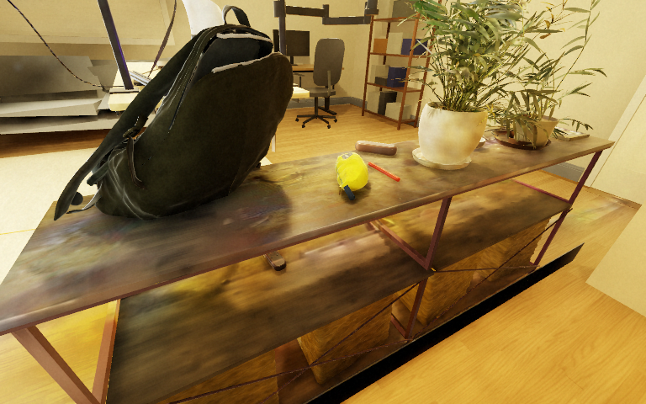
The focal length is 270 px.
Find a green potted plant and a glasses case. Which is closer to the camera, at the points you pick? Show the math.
Green potted plant: pixel (452, 137), depth ≈ 73.4 cm
Glasses case: pixel (389, 151), depth ≈ 86.6 cm
Compare the depths: 73.4 < 86.6
Answer: green potted plant
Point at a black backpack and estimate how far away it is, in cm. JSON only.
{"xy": [172, 165], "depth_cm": 47.3}
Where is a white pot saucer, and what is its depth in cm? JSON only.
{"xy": [463, 164], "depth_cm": 78.3}
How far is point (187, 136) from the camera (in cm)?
45.2
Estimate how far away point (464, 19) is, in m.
0.629
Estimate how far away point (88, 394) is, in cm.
48.5
